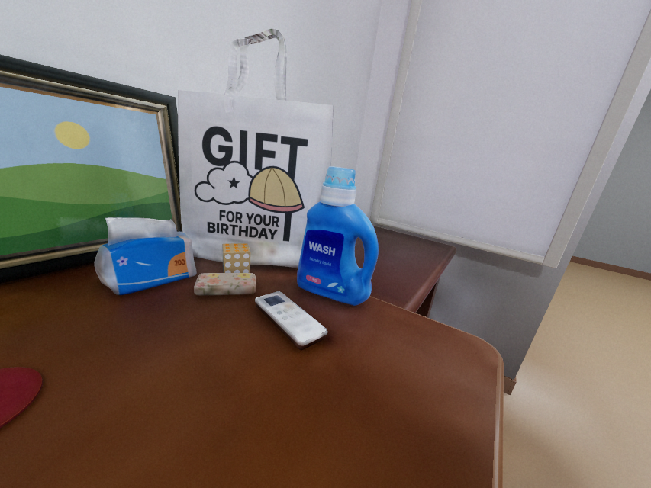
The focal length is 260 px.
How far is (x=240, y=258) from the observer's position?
0.523 metres

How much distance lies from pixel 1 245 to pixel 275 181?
0.477 metres

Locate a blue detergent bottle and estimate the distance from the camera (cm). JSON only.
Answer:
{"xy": [339, 264], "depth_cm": 46.6}

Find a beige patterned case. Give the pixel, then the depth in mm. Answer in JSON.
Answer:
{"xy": [214, 285], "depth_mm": 447}

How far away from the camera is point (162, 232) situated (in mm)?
476

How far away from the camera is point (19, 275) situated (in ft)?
1.337

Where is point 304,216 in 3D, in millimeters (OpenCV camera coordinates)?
(-56, -60, 568)

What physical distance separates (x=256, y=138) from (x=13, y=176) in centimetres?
41.1

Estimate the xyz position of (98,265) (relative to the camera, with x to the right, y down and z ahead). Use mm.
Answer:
(-384, 38, 407)

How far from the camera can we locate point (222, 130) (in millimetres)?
512

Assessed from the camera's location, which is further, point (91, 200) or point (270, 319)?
point (91, 200)

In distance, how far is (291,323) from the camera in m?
0.384

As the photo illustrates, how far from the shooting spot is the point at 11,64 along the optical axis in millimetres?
377

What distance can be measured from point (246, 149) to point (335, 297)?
0.350m

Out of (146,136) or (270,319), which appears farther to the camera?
(146,136)

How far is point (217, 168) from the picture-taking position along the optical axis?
53.3 centimetres

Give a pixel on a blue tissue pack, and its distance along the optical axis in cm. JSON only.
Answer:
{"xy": [149, 266], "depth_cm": 44.4}

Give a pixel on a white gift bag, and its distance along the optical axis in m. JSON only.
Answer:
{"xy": [262, 203], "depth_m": 0.557}

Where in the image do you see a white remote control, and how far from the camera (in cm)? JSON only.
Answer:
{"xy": [281, 306], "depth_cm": 42.4}

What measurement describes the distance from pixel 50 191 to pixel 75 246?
0.360 feet

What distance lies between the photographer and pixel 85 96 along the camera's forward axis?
1.532 ft

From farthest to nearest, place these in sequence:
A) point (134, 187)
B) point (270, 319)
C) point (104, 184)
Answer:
point (134, 187)
point (104, 184)
point (270, 319)
